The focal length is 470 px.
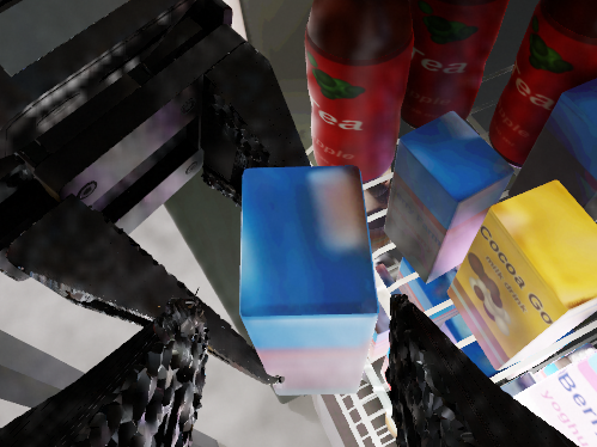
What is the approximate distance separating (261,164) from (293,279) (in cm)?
5.8

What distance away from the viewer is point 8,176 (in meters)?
0.12

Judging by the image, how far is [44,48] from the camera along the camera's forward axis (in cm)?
6.5

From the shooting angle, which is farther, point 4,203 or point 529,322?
point 529,322

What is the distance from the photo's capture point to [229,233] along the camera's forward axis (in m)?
0.53

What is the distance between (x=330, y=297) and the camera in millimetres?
96

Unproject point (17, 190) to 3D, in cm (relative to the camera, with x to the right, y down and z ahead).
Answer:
(-7.8, -0.9, 13.5)

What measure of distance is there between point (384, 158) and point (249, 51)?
140 mm

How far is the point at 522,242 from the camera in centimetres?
16.3

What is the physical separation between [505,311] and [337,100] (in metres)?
0.12

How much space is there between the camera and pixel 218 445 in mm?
1315

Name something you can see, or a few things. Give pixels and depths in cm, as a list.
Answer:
- red bottle (379,51): 20.0 cm
- yellow carton (558,248): 16.1 cm
- small blue topped carton (297,291): 9.8 cm

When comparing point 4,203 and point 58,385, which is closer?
point 4,203

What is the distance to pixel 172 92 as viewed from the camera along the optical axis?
0.430 feet

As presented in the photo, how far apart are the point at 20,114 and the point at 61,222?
54mm

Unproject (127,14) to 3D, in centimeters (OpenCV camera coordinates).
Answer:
(-2.5, -3.1, 7.1)

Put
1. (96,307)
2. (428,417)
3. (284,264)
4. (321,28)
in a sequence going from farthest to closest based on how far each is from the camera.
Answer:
(321,28), (96,307), (284,264), (428,417)

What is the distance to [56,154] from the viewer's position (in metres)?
0.12
